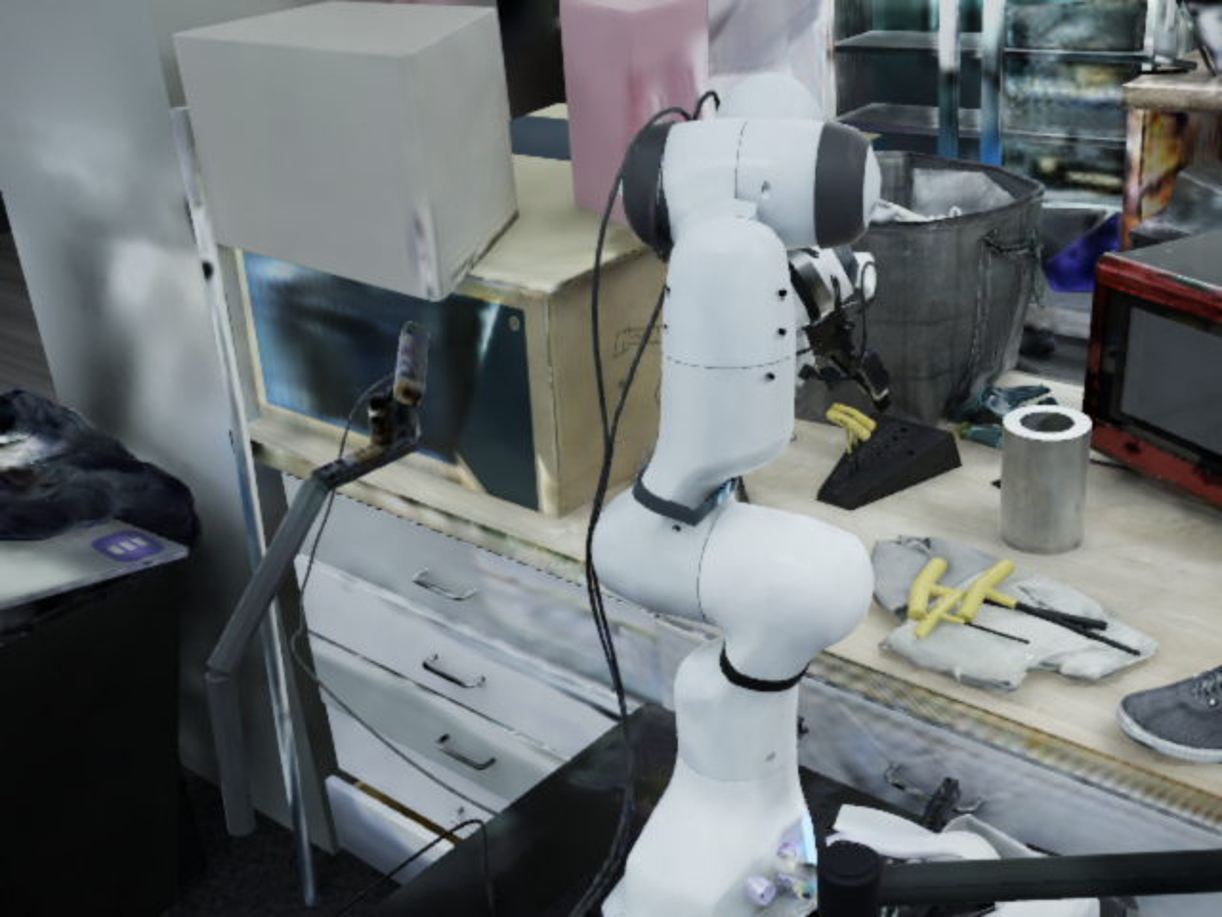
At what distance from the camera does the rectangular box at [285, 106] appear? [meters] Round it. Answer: That's 1.8 m.
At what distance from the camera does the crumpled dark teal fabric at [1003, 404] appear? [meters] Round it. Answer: That's 2.0 m.
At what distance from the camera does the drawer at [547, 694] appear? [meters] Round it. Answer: That's 1.9 m.
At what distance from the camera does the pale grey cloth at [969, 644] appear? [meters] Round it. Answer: That's 1.5 m.
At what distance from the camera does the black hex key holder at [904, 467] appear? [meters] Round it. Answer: That's 1.9 m.
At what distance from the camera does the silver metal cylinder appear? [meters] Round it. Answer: That's 1.7 m.
